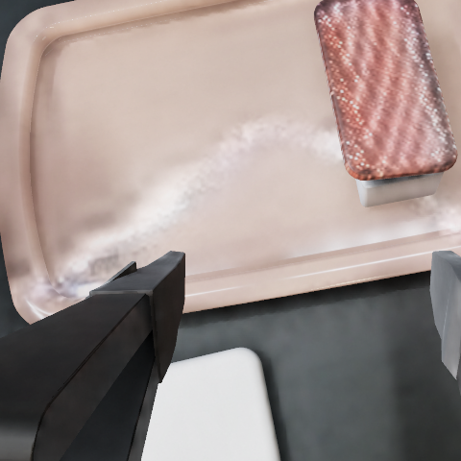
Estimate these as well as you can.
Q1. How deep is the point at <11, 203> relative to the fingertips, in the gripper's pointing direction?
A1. 0.090 meters

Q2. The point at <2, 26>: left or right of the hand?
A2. left

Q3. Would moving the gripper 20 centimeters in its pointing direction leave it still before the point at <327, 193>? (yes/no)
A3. no

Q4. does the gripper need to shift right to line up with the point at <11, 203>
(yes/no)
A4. no

